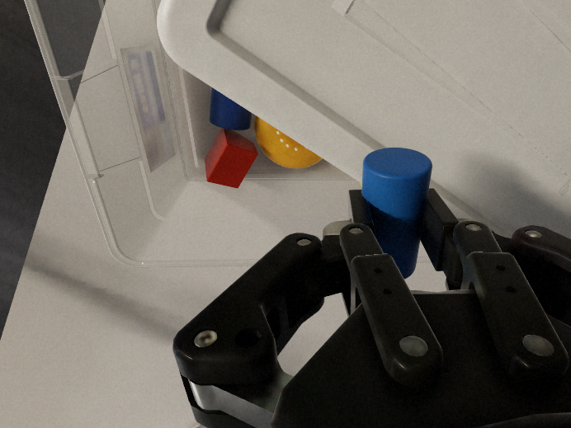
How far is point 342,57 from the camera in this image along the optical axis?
19.6 cm

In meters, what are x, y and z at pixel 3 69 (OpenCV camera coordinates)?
(-0.941, -0.481, 1.375)

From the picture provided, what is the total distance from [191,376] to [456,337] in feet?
0.203

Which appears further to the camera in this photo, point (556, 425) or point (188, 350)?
point (188, 350)

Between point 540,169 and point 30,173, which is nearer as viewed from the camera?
point 540,169

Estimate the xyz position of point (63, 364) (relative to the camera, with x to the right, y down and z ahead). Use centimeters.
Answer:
(-28.3, 20.1, 49.5)

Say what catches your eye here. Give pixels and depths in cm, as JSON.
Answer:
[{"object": "red block", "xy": [234, 156], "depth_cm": 31.3}]

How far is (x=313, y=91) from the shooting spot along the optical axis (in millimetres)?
205

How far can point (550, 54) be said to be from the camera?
0.187 m

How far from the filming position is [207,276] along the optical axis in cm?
42.0

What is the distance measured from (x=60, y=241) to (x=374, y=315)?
413mm

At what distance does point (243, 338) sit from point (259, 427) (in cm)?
2.0

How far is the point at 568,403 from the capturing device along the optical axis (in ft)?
0.197

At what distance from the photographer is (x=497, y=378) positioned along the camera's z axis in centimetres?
6.7

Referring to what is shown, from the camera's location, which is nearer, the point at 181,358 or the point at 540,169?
the point at 181,358

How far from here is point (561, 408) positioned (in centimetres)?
5.9

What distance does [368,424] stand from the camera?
0.204 feet

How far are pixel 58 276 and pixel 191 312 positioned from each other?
149mm
